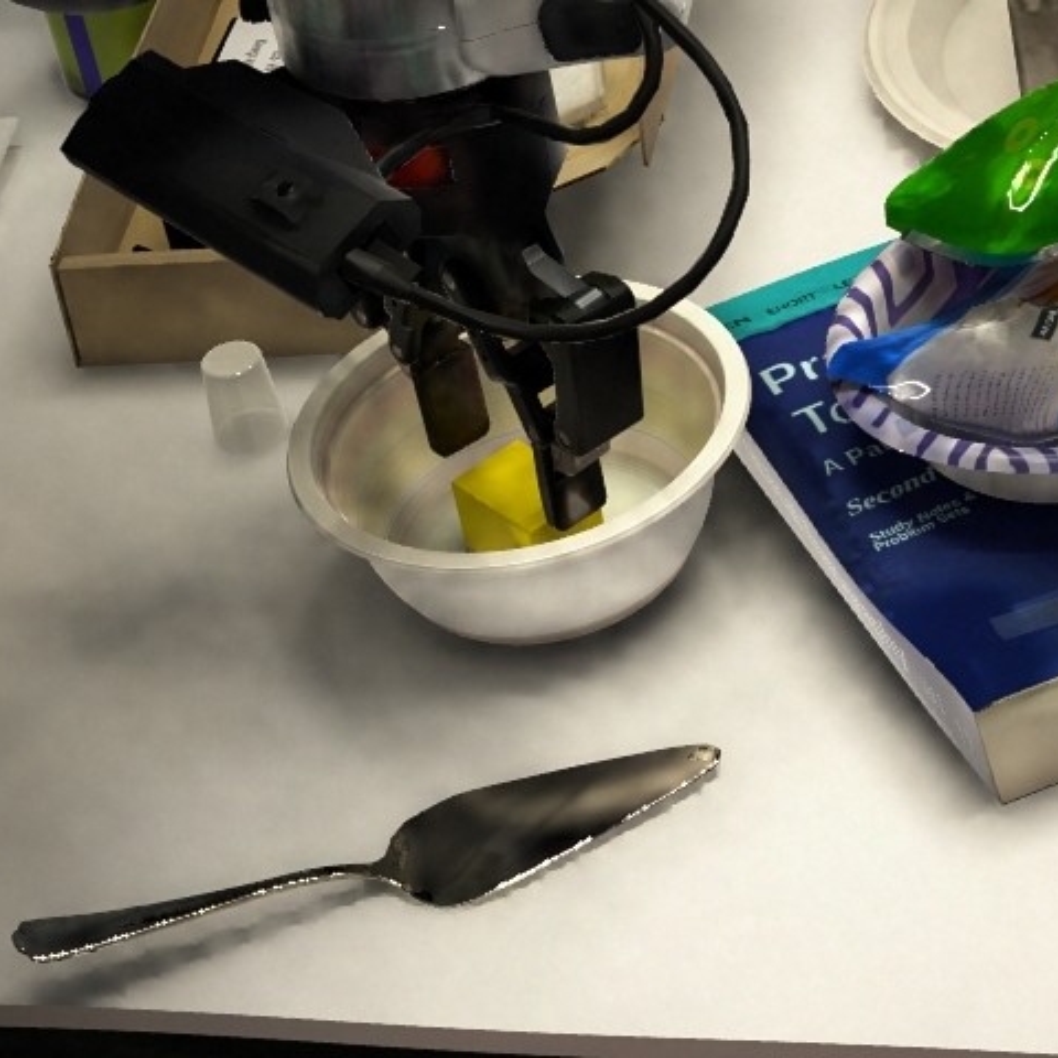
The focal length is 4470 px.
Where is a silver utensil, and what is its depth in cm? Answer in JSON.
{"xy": [560, 816], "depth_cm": 140.1}
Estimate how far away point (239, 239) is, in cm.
132.1
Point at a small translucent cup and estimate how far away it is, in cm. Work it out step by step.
Position in the image: (252, 404)
Edge pixels: (233, 341), (255, 451)
Apparent size = sqrt((255 - 233)^2 + (451 - 341)^2) = 112 px
Actual size ≈ 3.9 cm
Distance = focal length * actual size / apparent size = 4470 * 3.9 / 112 = 155.7 cm
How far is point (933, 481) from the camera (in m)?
1.44
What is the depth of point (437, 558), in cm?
142.0
